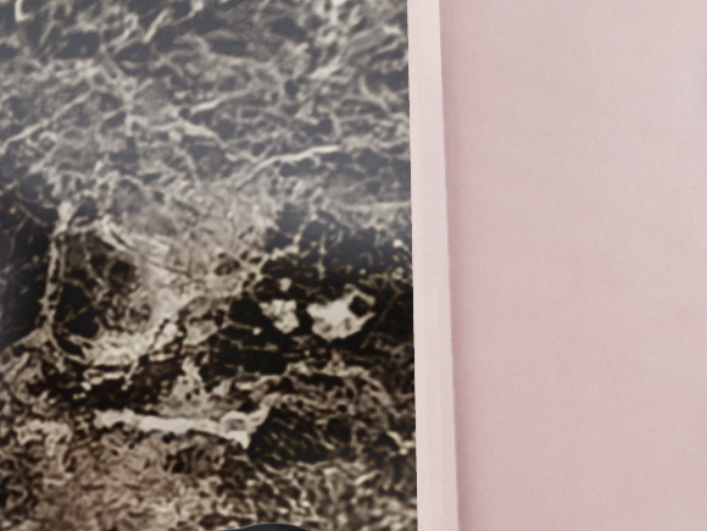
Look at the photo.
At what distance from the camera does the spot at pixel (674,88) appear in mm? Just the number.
134
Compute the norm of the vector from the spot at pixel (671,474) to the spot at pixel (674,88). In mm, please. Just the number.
61
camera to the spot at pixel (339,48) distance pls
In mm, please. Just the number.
231
